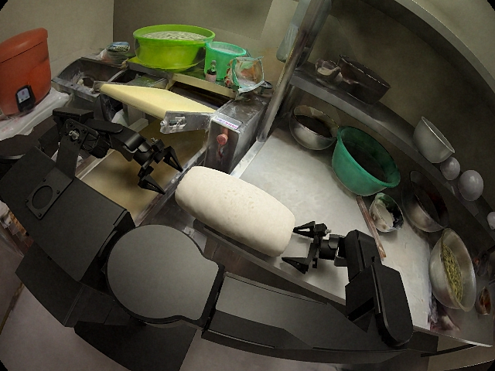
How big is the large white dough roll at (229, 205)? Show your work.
Actual size ~ 32.1 cm
Edge pixels: (180, 180), (290, 236)
Apparent size = sqrt((290 - 180)**2 + (236 - 180)**2) = 123 px
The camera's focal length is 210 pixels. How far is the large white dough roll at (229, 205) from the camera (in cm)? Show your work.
Distance from the camera = focal length * actual size / apparent size = 210 * 32.1 / 123 = 54.8 cm
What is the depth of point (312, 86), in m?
0.670
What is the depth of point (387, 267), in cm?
32.0
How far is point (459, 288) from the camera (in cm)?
56.3
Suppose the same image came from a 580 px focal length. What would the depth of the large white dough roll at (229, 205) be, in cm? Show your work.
Distance from the camera = focal length * actual size / apparent size = 580 * 32.1 / 123 = 151.4 cm
